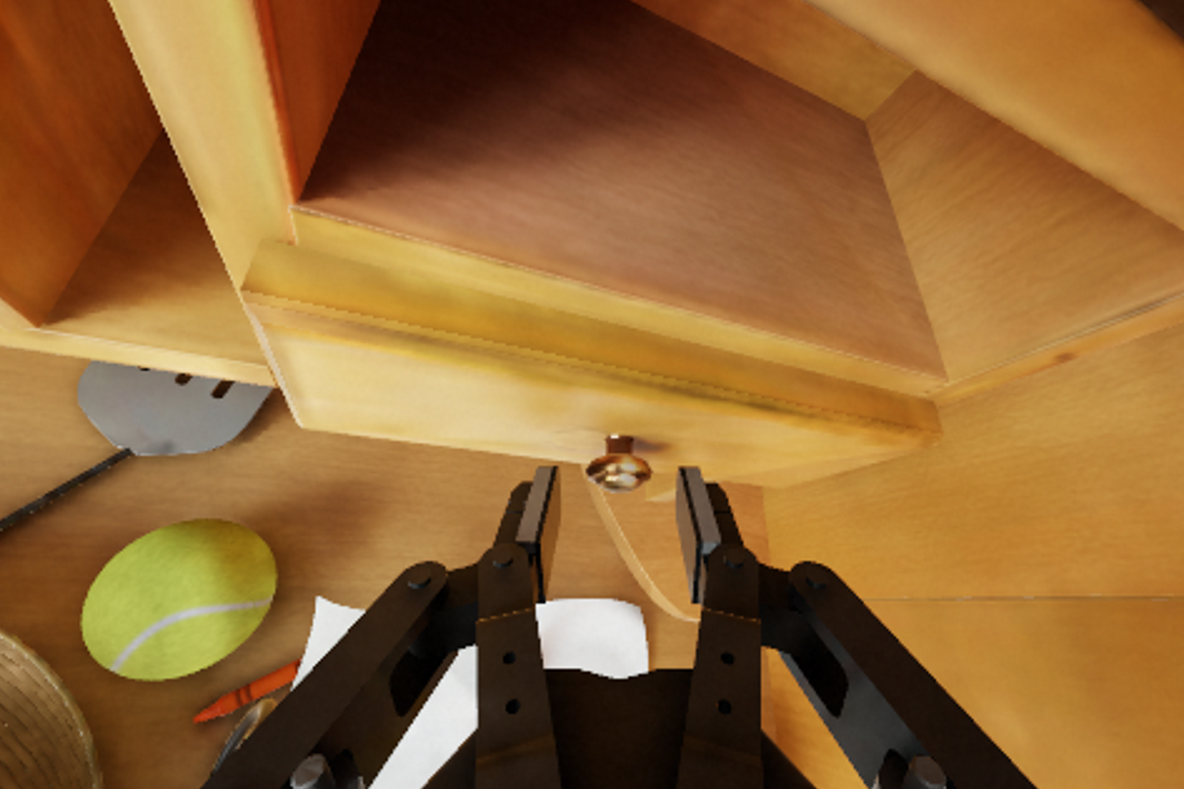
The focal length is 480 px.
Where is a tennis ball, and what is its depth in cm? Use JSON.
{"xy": [173, 612], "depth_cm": 19.5}
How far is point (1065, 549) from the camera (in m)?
0.215
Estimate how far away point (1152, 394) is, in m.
0.199
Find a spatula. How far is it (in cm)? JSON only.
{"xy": [148, 402], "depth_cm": 26.5}
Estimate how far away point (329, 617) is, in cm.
21.2
